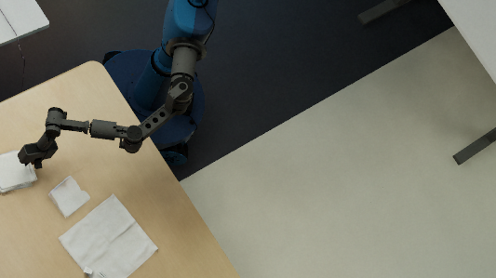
lens-to-white towel at column 111, row 235 distance ... 3.05 metres
width (the folded towel at column 72, row 192) ... 0.13 metres
the white towel at column 111, row 235 - width ... 0.31 metres
